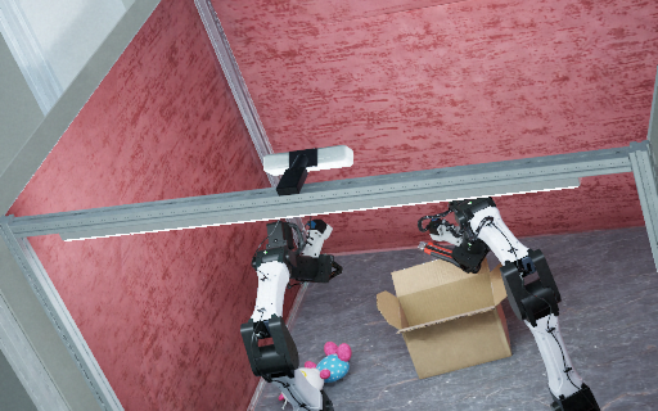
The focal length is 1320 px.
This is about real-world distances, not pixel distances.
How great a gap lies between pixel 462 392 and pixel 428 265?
320mm

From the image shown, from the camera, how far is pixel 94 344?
2.781m

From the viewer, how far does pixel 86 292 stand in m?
2.774

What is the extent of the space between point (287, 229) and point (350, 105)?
518 millimetres

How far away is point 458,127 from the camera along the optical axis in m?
3.360

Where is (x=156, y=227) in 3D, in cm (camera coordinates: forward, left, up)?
(242.0, 31.8, -4.1)

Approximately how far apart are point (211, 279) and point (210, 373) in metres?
0.232

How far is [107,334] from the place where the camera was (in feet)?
9.285

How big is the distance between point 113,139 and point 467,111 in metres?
0.921

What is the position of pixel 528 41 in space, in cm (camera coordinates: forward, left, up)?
(314.8, -47.8, 39.2)

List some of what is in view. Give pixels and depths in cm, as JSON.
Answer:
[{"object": "brown cardboard box", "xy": [455, 323], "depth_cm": 307.7}]

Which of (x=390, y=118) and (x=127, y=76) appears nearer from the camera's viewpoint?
(x=127, y=76)

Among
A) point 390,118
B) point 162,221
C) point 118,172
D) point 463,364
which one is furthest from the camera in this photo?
point 390,118

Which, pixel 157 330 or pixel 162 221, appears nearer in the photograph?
pixel 162 221

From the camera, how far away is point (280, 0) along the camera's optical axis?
3273 millimetres

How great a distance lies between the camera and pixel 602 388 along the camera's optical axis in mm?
2953

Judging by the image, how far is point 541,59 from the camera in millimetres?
3169

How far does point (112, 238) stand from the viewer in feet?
9.468
